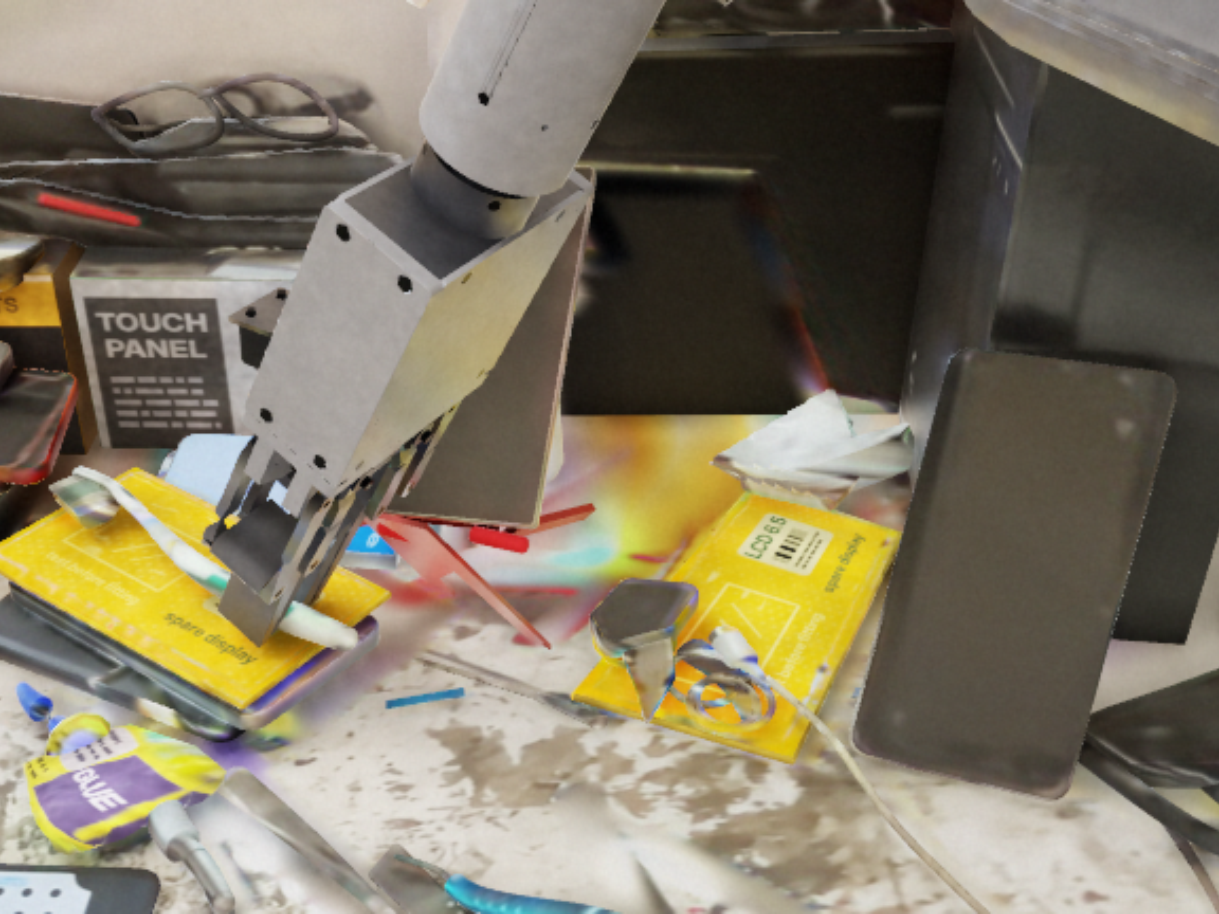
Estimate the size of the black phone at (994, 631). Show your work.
Physical size ≈ 16.0 cm
Edge pixels: (955, 778), (1067, 360)
Size in the image = √((1067 − 955)² + (778 − 360)²) = 433 px
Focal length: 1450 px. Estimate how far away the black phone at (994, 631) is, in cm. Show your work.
Depth = focal length × physical size / size in the image = 1450 × 16.0 / 433 = 53.6 cm
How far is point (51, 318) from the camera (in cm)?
70.5
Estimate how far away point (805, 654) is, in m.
0.593
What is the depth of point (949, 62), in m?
0.667
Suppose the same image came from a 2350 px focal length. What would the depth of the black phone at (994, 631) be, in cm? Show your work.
Depth = focal length × physical size / size in the image = 2350 × 16.0 / 433 = 86.8 cm
